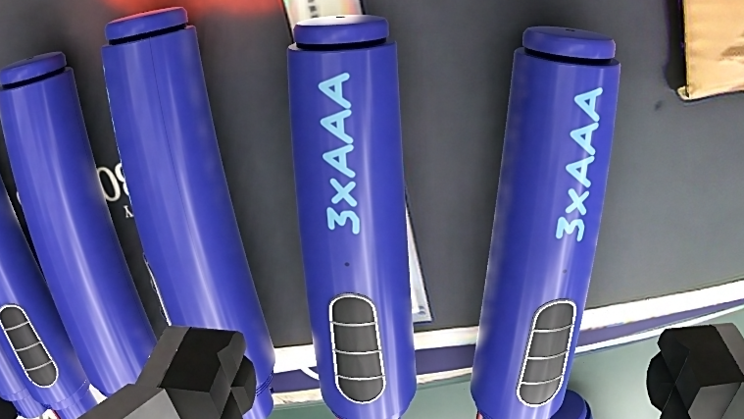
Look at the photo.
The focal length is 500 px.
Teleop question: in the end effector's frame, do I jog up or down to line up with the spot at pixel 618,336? Down
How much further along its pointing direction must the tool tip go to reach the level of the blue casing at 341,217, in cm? 6.0 cm
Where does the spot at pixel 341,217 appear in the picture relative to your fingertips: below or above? Above
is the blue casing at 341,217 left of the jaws Yep
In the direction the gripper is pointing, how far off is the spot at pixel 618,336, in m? 0.094 m
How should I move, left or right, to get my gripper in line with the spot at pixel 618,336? Right
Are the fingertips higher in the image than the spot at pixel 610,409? Yep
